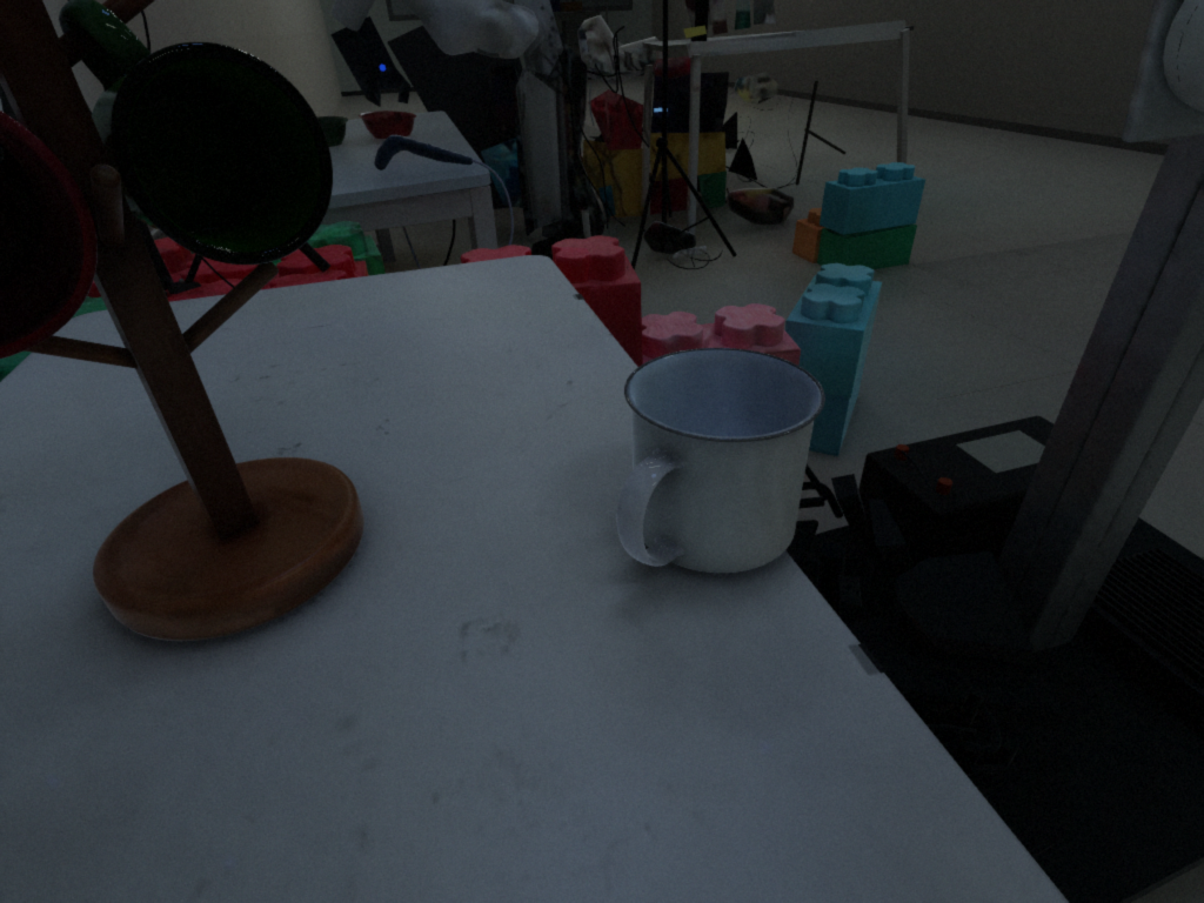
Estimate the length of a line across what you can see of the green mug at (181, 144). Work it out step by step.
Real size ~ 8.3 cm
Edges: (154, 227), (216, 43)
Size in the image = sqrt((216 - 154)**2 + (227 - 43)**2) = 194 px
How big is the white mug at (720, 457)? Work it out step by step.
Real size ~ 13.8 cm
Edges: (713, 572), (727, 348)
Size in the image = sqrt((727 - 713)**2 + (572 - 348)**2) = 224 px
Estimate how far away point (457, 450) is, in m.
0.497
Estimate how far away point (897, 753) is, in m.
0.282
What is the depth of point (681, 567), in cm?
38.2
